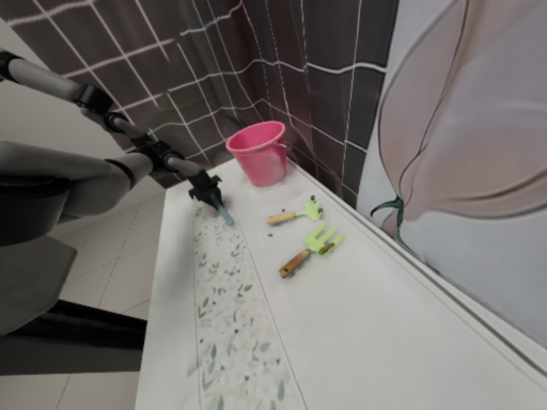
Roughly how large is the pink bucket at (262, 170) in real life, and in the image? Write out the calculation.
True size ≈ 24.3 cm
Edge pixels: (250, 126), (278, 182)
Size in pixels = √((278 - 250)² + (182 - 126)²) = 63 px
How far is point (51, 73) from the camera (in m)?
0.407
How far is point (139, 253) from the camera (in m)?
1.578
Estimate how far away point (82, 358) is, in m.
0.435
